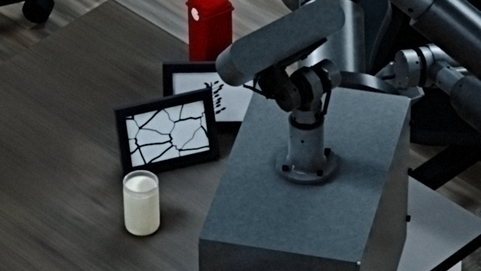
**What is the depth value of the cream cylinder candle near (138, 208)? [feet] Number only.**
14.1

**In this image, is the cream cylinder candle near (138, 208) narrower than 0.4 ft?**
Yes

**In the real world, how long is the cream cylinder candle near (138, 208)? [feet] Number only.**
0.3

